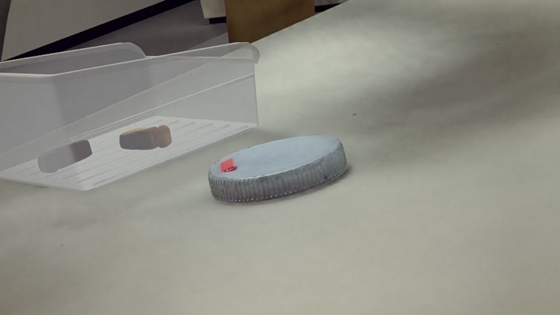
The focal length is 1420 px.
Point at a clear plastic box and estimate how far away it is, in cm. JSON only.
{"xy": [155, 116], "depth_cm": 57.3}
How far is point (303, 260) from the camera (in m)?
0.422
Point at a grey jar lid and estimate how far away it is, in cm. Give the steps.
Location: (232, 174)
Edges: (209, 184), (345, 154)
Span in pixels = sqrt((345 - 209)^2 + (184 - 154)^2) = 139 px
Actual span ≈ 5.0 cm
Depth = focal length * actual span / span in pixels = 1420 * 5.0 / 139 = 51.1 cm
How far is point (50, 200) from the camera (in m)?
0.566
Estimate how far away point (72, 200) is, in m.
0.558
